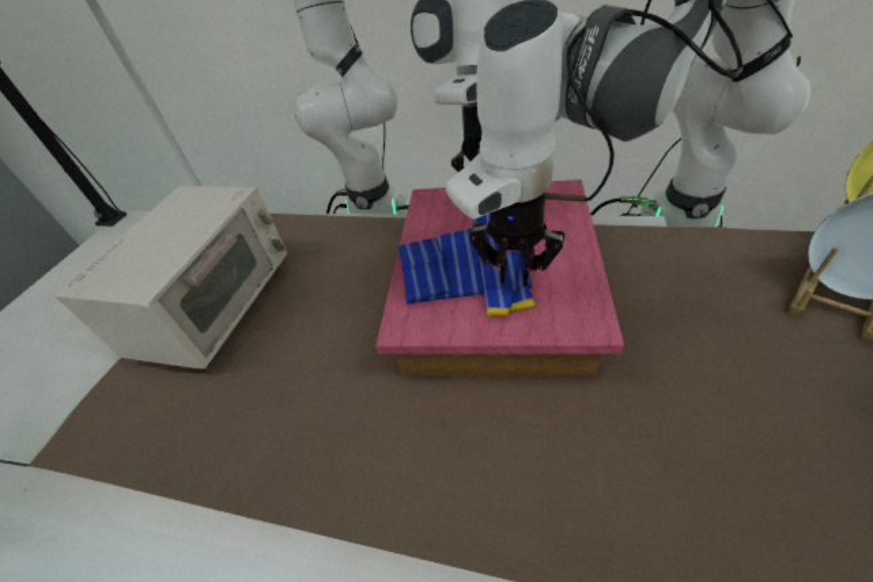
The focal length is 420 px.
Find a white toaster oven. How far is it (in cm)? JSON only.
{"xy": [196, 257], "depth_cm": 75.9}
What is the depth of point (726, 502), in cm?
57.1
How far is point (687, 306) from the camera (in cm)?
80.3
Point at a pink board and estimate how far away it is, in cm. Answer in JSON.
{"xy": [460, 337], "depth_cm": 67.3}
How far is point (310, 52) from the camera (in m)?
0.95
